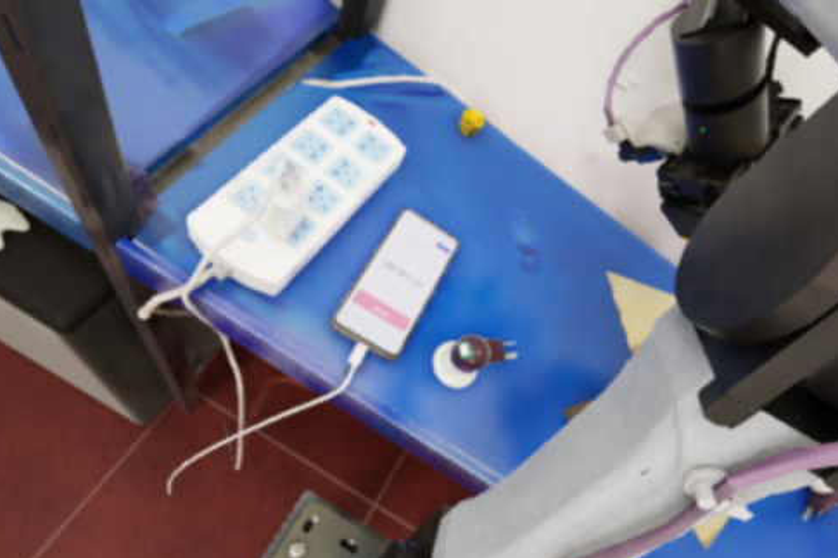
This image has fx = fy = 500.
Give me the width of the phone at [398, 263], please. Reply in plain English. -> It's about 7 cm across.
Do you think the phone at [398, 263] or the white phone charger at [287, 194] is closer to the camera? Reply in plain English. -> The white phone charger is closest.
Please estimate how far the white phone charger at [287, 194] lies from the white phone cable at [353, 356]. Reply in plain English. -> Estimated: 15 cm.
